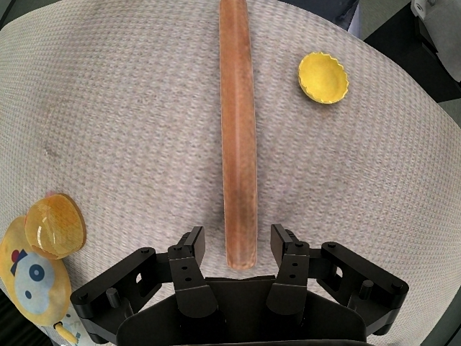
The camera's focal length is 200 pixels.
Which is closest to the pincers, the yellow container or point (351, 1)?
The yellow container
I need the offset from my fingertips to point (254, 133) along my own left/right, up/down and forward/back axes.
Right: 0.5 inches, then up: 3.1 inches, then forward: 0.2 inches
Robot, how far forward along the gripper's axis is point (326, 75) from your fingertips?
0.9 inches
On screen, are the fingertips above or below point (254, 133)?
Below
